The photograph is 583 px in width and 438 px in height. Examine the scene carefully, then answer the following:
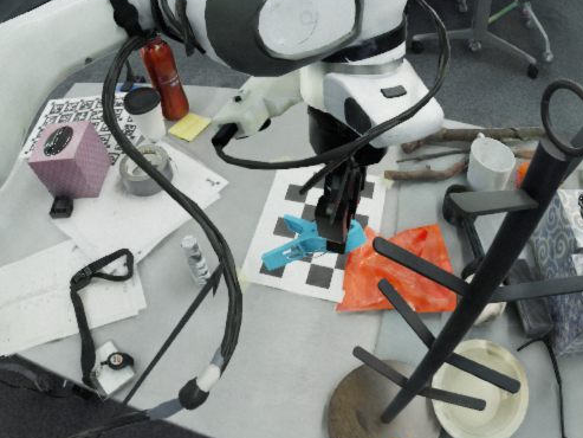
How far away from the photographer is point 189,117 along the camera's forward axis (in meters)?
1.00

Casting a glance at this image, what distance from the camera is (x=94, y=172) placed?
2.778 feet

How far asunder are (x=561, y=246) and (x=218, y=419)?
604mm

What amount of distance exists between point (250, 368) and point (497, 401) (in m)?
0.39

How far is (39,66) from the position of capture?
0.885 feet

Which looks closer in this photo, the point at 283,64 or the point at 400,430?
the point at 283,64

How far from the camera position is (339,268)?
29.56 inches

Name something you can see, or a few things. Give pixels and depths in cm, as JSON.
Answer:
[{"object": "pink tissue box", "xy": [84, 161], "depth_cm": 80.8}, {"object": "black hanger stand", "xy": [354, 411], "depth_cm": 59.0}]

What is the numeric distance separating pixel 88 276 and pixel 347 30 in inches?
25.99

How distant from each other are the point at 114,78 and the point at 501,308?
60.7 centimetres

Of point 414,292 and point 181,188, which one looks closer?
point 414,292

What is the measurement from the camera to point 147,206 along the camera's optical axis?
2.771 feet

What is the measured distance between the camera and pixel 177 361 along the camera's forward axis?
66.0 centimetres

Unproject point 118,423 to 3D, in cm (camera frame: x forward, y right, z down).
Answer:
(25.7, -10.8, 13.5)

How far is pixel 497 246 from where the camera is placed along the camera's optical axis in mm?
249

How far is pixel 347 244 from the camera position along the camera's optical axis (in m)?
0.49

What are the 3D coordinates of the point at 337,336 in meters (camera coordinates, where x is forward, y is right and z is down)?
(0.681, 0.076, 0.179)

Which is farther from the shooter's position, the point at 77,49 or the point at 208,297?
the point at 208,297
